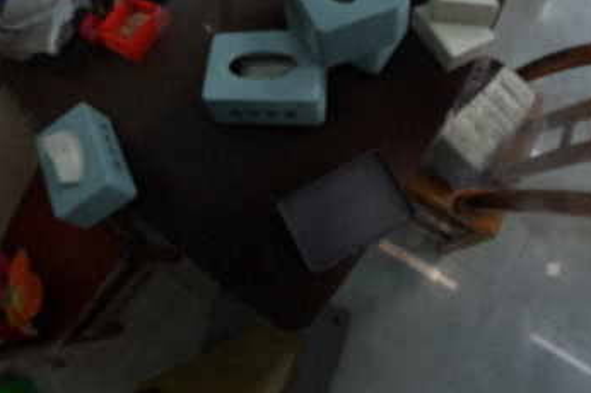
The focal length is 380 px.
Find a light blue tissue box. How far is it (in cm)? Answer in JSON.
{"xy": [357, 33], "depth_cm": 41.2}
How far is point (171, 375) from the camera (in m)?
0.54
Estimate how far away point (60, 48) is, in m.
0.64
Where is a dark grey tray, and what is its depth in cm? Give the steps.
Position in the image: (323, 233)
Edges: (293, 239), (399, 182)
Apparent span = sqrt((399 - 293)^2 + (239 - 182)^2) = 120 px
Physical span: about 15.7 cm
Depth = focal length * physical span / apparent span = 380 * 15.7 / 120 = 49.7 cm
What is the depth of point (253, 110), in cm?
49.2
